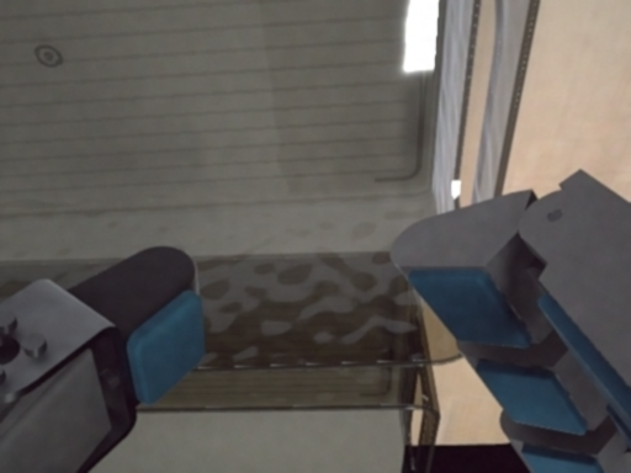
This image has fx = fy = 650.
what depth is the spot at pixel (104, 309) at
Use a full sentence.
The scene depth at the spot at pixel (104, 309) is 127 mm.

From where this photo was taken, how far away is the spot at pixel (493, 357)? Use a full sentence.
The z-distance from the camera to the spot at pixel (493, 357) is 146 mm.

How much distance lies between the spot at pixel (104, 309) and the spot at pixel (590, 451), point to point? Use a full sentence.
The real-world distance between the spot at pixel (104, 309) and the spot at pixel (590, 451) is approximately 113 mm.

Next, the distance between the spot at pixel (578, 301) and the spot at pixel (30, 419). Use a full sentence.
The estimated distance from the spot at pixel (30, 419) to the spot at pixel (578, 301) is 90 mm.

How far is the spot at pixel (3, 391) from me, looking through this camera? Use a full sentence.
The depth of the spot at pixel (3, 391) is 105 mm.

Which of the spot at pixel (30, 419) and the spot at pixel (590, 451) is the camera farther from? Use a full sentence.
When the spot at pixel (30, 419) and the spot at pixel (590, 451) are compared by camera distance, the farther is the spot at pixel (590, 451).

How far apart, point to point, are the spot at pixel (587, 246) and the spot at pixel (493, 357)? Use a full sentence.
The straight-line distance between the spot at pixel (587, 246) and the spot at pixel (493, 357) is 46 mm.

